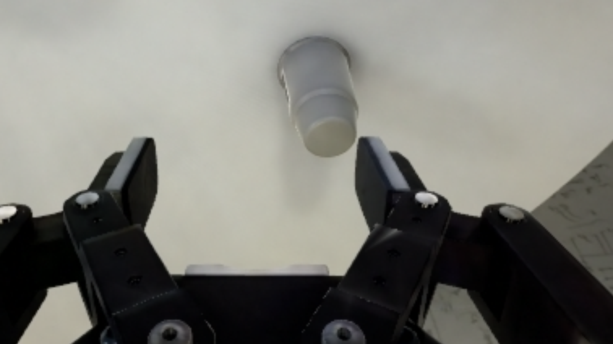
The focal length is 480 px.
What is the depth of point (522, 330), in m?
0.100
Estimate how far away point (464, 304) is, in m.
1.140
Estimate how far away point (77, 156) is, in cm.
35.1
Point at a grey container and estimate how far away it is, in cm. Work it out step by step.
Pixel: (307, 83)
Opposite edges: (288, 107), (353, 86)
Size in pixels = √((353 - 288)² + (107 - 86)²) = 68 px
Physical size ≈ 3.8 cm
Depth = focal length · physical size / size in pixels = 480 · 3.8 / 68 = 26.8 cm
